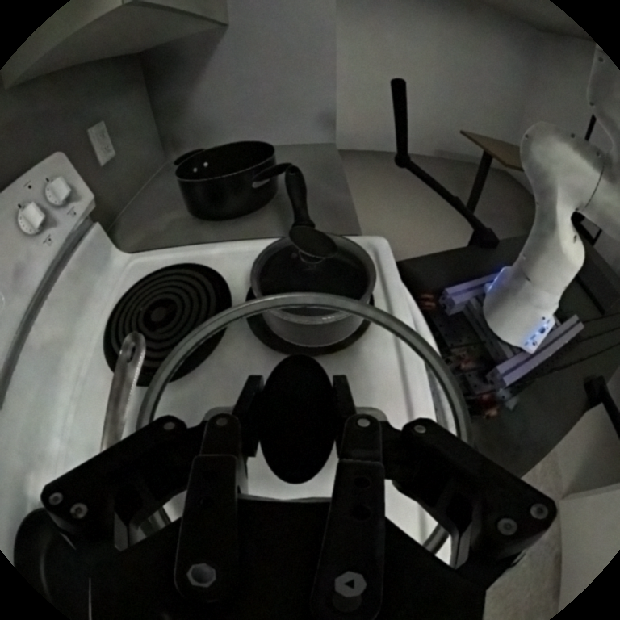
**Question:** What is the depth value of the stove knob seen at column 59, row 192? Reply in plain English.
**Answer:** 270mm or so.

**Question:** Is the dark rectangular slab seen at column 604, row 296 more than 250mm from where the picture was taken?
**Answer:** Yes.

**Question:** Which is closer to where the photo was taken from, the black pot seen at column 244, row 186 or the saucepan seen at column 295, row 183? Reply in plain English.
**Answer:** That would be the saucepan.

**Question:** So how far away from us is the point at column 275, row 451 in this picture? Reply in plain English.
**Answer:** Looks like 101mm.

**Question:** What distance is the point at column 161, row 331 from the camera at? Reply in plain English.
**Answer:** I'd estimate 353mm.

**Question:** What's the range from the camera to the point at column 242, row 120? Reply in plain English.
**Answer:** Approximately 732mm.

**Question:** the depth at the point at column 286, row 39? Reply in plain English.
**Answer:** Close to 514mm.

